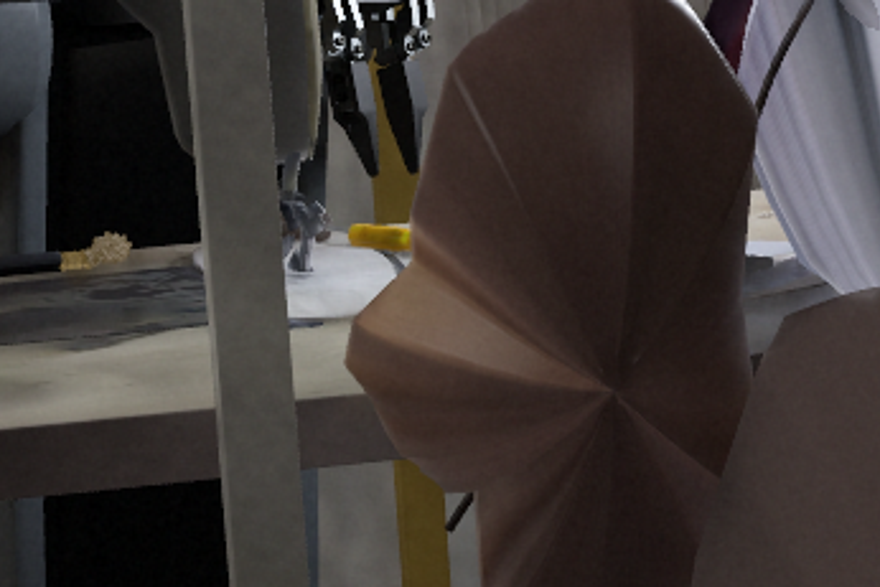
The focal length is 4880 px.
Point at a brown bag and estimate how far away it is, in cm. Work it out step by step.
Location: (626, 374)
Edge pixels: (348, 333), (747, 341)
Span in pixels = sqrt((747 - 348)^2 + (341 - 333)^2) = 399 px
True span ≈ 16.7 cm
Distance = focal length * true span / span in pixels = 4880 * 16.7 / 399 = 204.3 cm
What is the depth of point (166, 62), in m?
2.434
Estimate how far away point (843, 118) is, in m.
2.297
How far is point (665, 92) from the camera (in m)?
2.003
